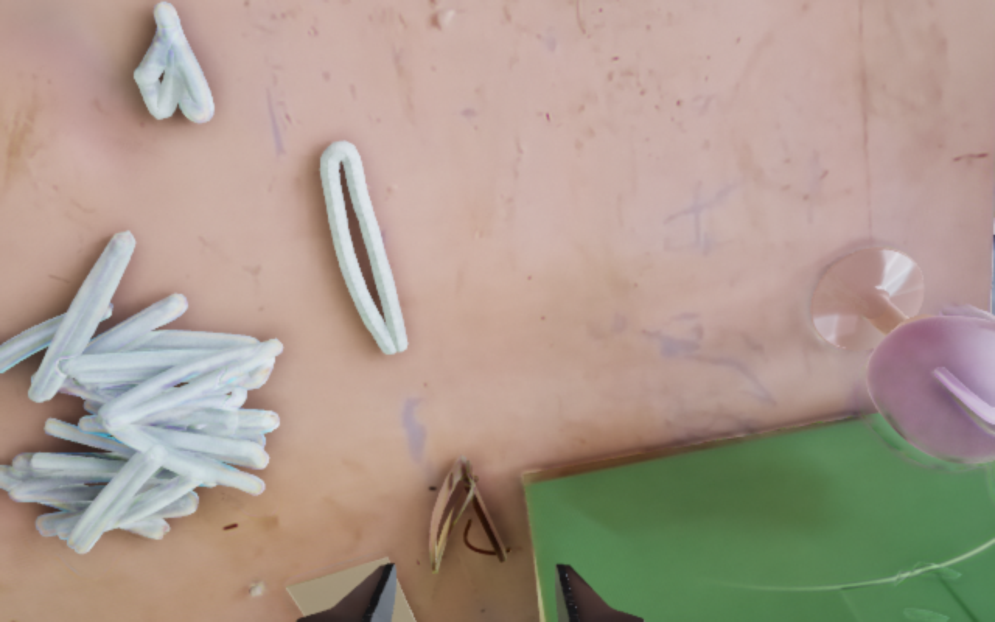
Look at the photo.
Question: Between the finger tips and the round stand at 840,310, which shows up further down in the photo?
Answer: The finger tips.

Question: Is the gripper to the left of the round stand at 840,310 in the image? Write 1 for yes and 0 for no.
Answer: 1

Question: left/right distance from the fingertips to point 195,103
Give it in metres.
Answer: Left: 0.107 metres.

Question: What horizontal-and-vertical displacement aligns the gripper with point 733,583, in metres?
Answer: Right: 0.093 metres, then down: 0.066 metres.

